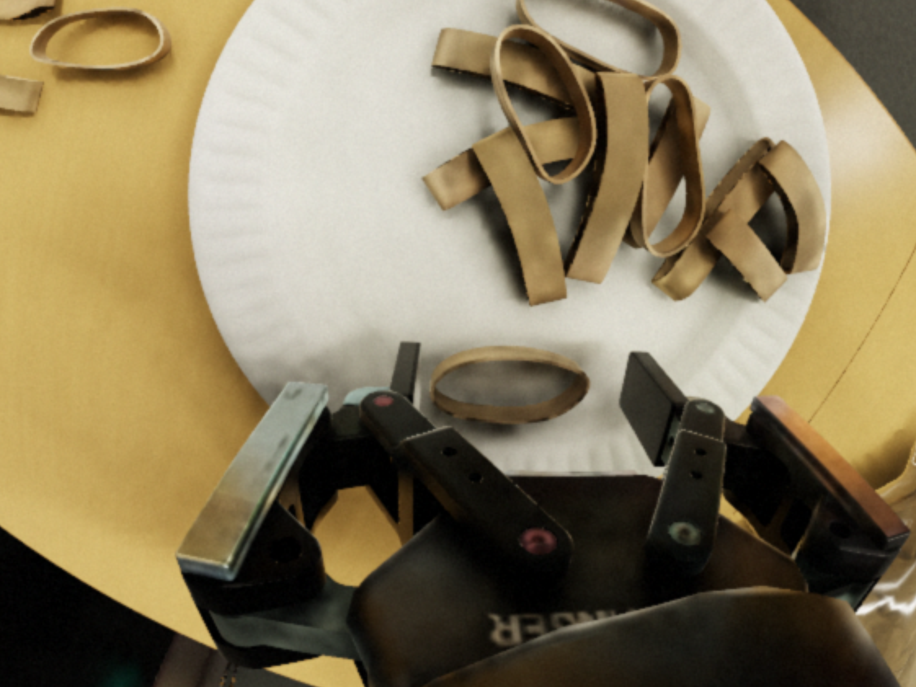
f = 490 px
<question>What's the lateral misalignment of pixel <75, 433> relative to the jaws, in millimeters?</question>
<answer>213 millimeters to the left or so.</answer>
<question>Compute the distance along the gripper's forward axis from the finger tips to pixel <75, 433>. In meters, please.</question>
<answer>Still 0.007 meters.</answer>
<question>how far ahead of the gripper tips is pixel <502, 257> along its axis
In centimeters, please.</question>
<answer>About 0.7 centimeters.</answer>
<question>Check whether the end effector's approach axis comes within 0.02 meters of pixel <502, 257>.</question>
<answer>Nope</answer>
